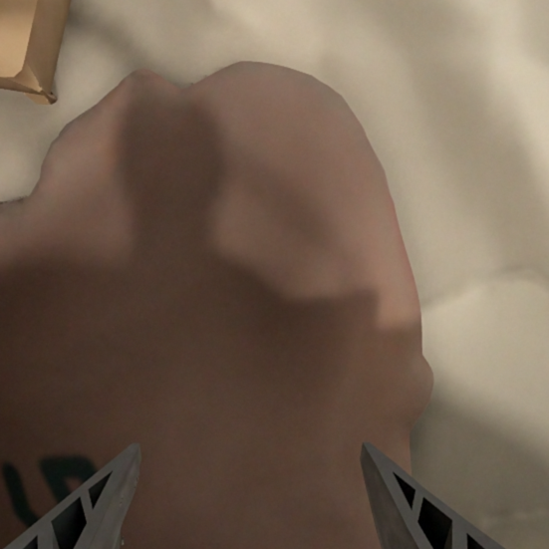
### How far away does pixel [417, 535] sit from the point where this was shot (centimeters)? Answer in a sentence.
It's roughly 7.5 cm from the lens.

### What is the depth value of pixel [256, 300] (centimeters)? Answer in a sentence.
It's 15.2 cm away.

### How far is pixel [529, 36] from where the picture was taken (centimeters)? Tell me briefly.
Somewhere near 19.6 cm.

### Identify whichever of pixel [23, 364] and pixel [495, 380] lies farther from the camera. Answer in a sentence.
It would be pixel [495, 380].

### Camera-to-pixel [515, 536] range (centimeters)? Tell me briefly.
18.3 cm from the camera.

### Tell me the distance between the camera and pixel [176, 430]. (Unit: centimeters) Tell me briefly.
About 14.7 cm from the camera.

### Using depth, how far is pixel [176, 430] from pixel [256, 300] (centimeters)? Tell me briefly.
Approximately 4.5 cm.

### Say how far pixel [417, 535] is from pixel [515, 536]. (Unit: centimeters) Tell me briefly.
13.8 cm

